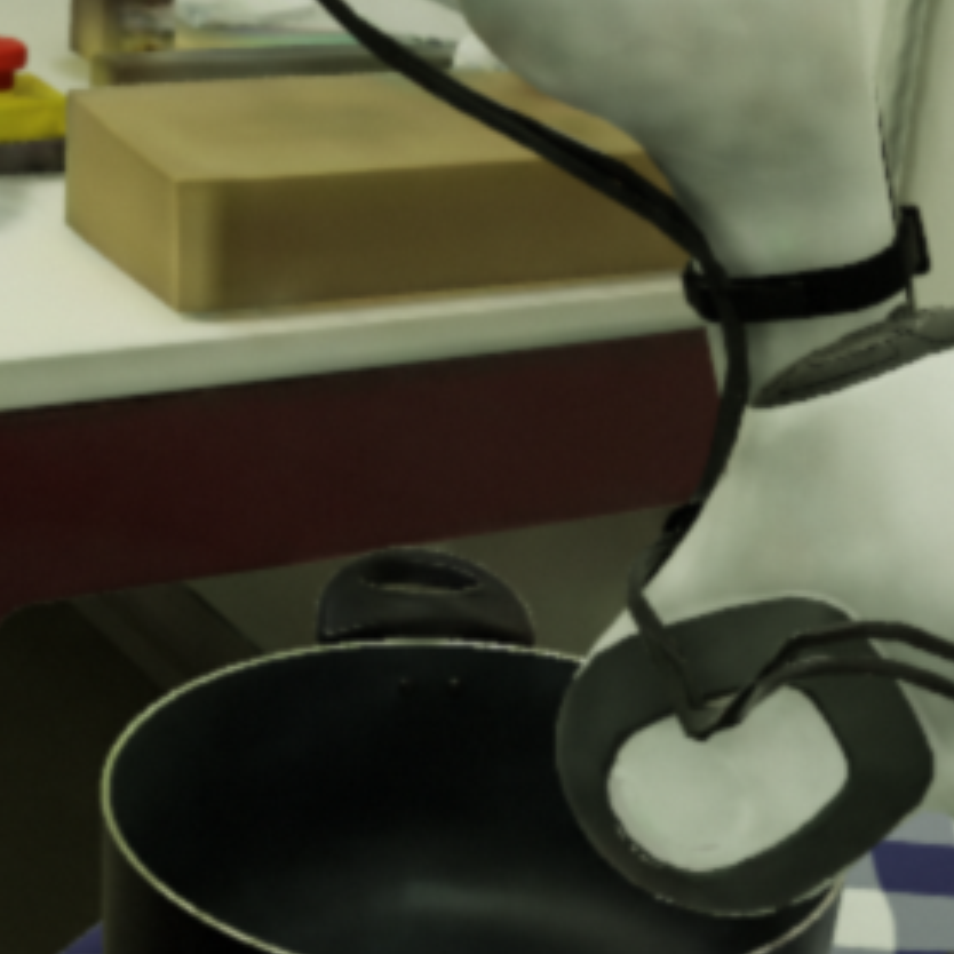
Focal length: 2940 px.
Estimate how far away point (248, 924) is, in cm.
106.2
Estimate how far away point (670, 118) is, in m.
0.77
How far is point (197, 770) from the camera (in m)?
1.03
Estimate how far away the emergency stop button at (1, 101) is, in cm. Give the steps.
Physical size ≈ 8.2 cm
Opposite edges: (1, 38), (1, 175)
Size in the image = 175 - 38 = 137 px
Distance from the camera = focal length · physical size / size in the image = 2940 · 8.2 / 137 = 176.0 cm
